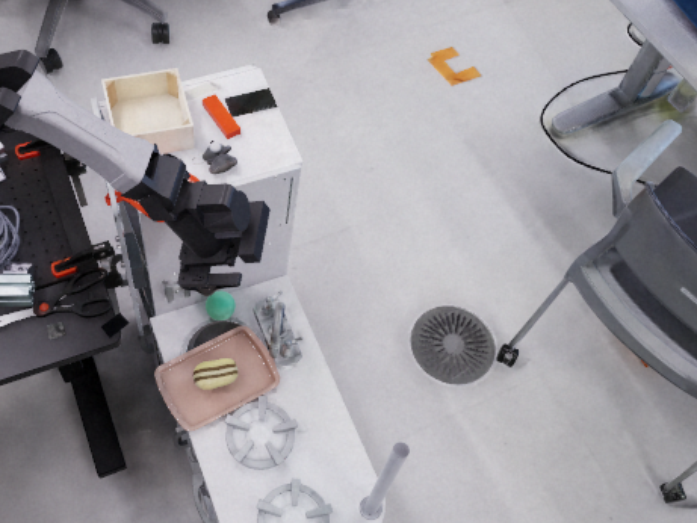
Does the office chair near (53,15) lie farther from the camera than the grey plushy near (221,157)?
Answer: Yes.
Work out which of the red block near (218,115) and pixel (619,92) is closer to the camera.
Answer: red block near (218,115)
From the viewpoint of this shot, is the yellow plushy near (210,377) under 3.2 m away?
Answer: Yes.
How far does the camera sit from pixel (625,94) in metres? Leave out the unit.
Answer: 2.7
Pixel (528,245) is how far from the office chair near (53,15) in metres? Leave out the unit.
Answer: 1.6
What's the camera depth reading for pixel (528,245) in metres? Leave out the unit.
Answer: 2.4
Of pixel (383,436) and the pink tray near (176,395), which sits deeper in the scene?
Answer: pixel (383,436)
